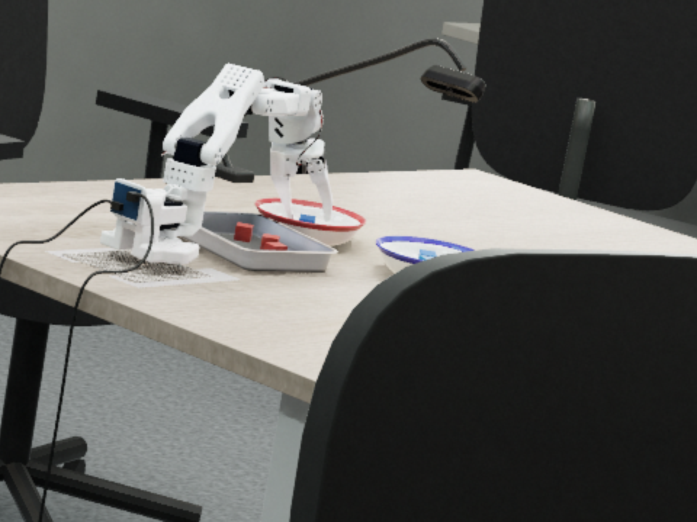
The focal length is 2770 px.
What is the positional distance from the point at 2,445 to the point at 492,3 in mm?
1317

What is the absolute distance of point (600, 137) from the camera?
508.8 centimetres

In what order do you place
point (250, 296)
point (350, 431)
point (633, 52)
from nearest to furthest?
point (350, 431) < point (250, 296) < point (633, 52)

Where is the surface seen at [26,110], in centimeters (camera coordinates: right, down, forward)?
(-53.2, -24.9, 457.6)

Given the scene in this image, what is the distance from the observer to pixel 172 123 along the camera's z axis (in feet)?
14.82

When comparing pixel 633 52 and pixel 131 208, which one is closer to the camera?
pixel 131 208

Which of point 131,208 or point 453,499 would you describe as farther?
point 131,208

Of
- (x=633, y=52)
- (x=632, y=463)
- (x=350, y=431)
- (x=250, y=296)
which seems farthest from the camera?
(x=633, y=52)

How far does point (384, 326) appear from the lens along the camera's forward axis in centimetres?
160.3

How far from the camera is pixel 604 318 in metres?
1.69

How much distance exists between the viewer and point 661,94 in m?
5.02

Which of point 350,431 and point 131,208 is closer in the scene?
point 350,431

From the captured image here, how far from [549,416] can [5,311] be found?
8.246 feet

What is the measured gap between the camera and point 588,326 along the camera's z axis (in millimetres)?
1686

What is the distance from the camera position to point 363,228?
11.769 ft

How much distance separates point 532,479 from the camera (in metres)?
1.68

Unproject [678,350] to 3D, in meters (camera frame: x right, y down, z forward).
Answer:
(0.206, 0.056, 1.728)

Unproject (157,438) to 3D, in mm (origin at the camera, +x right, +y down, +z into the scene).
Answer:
(-354, 330, 5139)

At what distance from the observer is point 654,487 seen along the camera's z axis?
172.9cm

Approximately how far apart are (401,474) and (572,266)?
0.17 meters

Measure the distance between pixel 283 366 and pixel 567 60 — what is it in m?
2.35

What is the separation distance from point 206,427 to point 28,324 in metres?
0.97

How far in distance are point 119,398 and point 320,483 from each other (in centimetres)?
380.2
